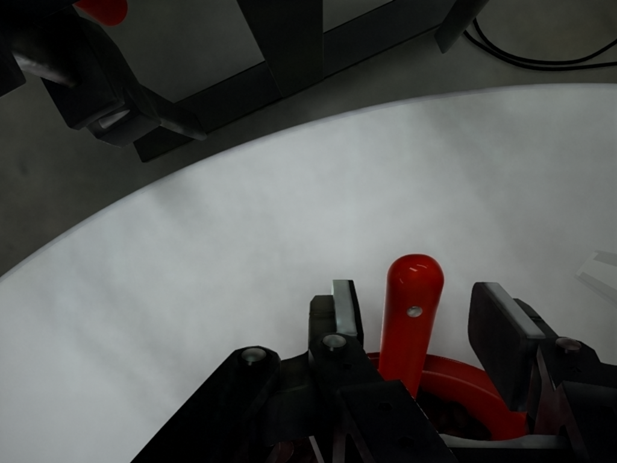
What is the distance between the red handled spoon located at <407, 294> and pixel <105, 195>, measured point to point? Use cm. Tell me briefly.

Close to 93.4 cm.

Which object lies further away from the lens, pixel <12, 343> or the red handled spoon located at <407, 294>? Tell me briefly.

It's pixel <12, 343>.

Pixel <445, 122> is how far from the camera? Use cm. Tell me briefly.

I'd say 24.2 cm.

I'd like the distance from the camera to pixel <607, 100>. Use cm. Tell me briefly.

The depth is 24.0 cm.

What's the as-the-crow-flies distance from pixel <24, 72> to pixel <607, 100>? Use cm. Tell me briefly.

About 100.8 cm apart.

